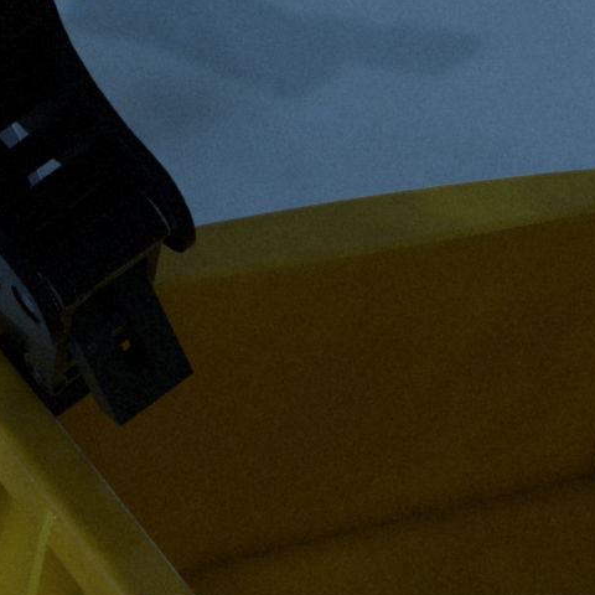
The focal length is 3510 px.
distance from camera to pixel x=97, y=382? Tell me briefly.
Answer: 0.495 meters or so.
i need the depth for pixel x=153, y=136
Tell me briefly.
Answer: Looks like 0.765 meters.
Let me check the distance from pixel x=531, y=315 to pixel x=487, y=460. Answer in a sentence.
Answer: My estimate is 0.036 meters.
